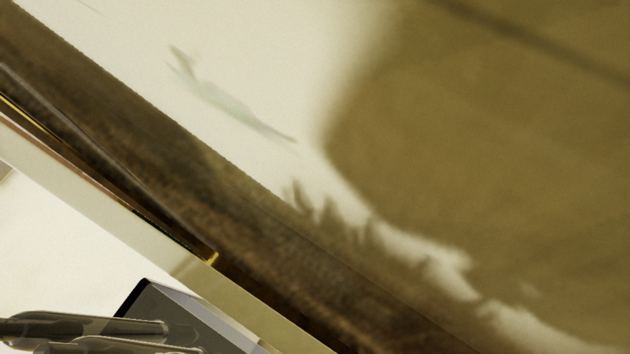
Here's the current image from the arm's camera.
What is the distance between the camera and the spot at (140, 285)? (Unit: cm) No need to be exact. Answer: 18 centimeters
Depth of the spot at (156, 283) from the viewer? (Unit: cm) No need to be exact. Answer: 19 centimeters
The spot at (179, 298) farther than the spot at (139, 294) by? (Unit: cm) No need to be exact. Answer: 4 centimeters
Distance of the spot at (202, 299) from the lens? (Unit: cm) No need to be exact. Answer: 25 centimeters
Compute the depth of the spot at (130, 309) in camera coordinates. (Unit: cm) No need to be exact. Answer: 18 centimeters
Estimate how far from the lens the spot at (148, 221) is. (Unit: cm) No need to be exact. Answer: 115 centimeters
